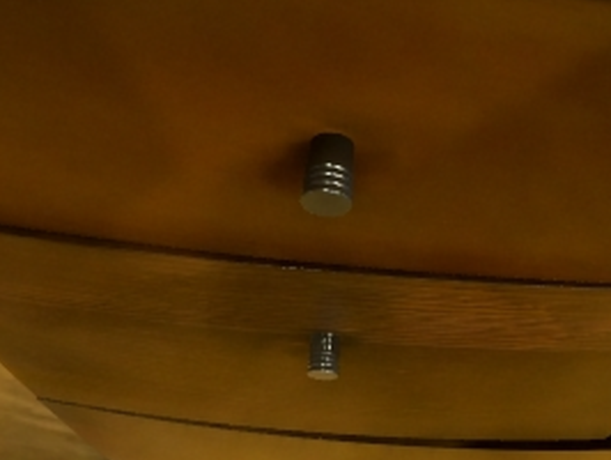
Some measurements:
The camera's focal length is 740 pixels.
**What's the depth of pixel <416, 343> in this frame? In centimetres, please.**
28

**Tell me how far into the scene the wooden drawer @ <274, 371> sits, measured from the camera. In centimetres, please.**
33

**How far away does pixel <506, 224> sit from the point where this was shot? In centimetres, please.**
20

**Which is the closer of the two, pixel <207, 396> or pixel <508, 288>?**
pixel <508, 288>

